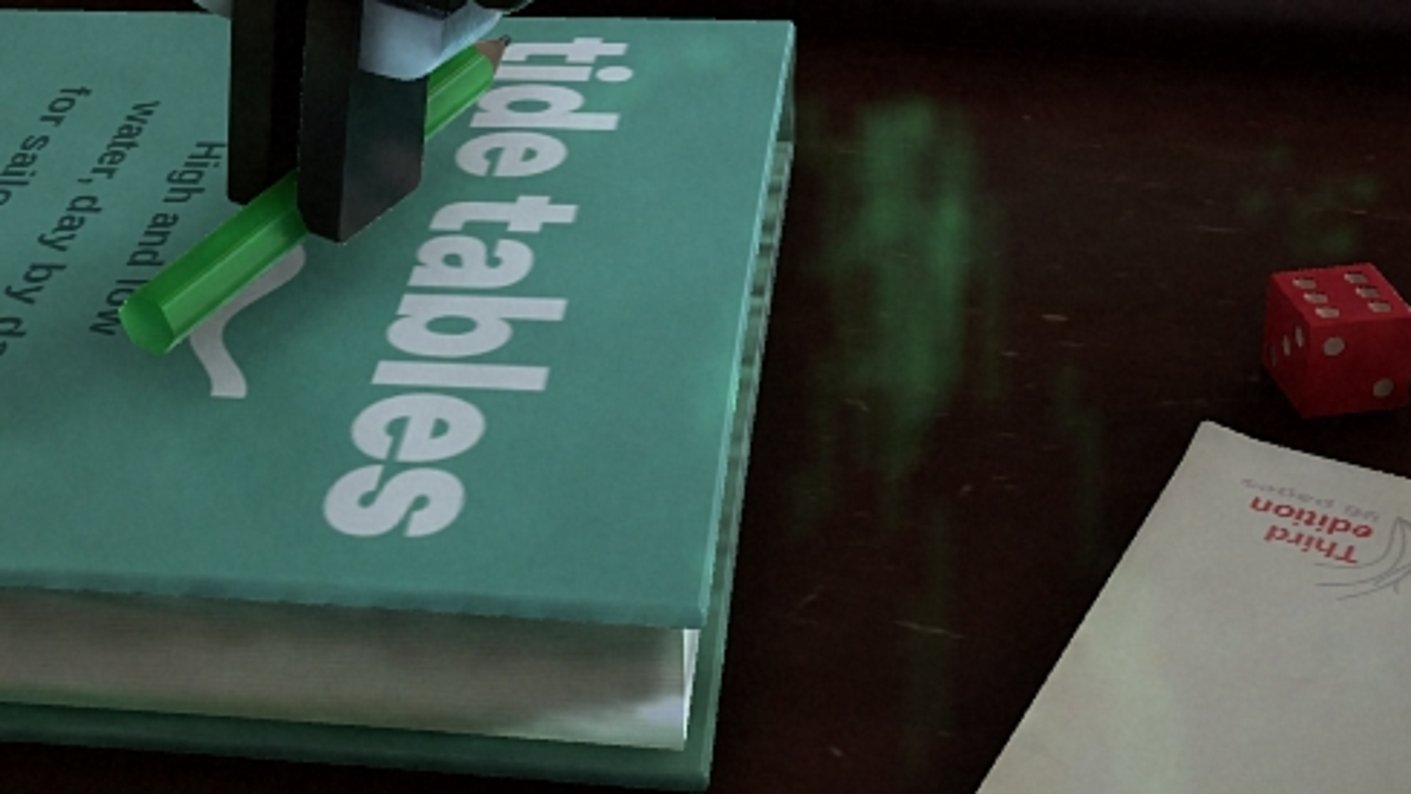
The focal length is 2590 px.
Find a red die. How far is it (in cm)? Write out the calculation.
Location: (1351, 359)
Edges: (1331, 269), (1346, 412)
Apparent span = √((1346 − 1331)² + (412 − 269)²) = 144 px
Real span ≈ 2.0 cm
Distance from the camera = focal length × real span ÷ apparent span = 2590 × 2.0 ÷ 144 = 36.0 cm
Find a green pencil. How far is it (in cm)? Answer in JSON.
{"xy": [188, 275], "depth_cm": 32.7}
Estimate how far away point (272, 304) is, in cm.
34.8
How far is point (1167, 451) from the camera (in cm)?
34.9
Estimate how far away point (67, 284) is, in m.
0.358
